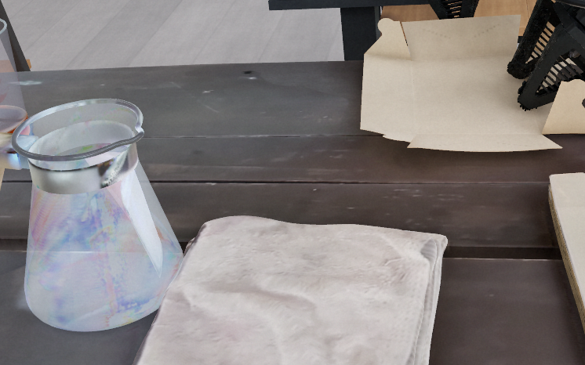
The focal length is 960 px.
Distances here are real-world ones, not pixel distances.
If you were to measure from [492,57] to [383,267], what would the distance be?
1.318 ft

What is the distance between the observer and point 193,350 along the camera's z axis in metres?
0.588

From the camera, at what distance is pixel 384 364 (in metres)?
0.561

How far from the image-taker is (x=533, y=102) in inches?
33.44

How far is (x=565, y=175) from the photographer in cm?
71.6

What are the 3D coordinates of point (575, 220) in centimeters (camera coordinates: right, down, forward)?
(19.7, 2.6, 66.9)

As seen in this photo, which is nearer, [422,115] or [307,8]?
[422,115]

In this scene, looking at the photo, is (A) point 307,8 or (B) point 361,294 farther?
(A) point 307,8

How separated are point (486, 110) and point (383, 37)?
162 millimetres

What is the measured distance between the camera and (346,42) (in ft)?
3.886

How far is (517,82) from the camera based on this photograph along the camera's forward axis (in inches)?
35.94

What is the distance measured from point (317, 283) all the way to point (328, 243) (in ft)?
0.166

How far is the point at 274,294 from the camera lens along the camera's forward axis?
0.632m

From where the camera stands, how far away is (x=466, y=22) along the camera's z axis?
3.282 ft

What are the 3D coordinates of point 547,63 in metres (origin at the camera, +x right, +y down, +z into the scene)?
(0.219, -0.102, 0.822)

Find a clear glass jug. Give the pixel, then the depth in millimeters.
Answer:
[86,222], 614 millimeters

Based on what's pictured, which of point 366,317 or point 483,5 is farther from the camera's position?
point 483,5

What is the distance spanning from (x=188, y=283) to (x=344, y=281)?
0.105 m
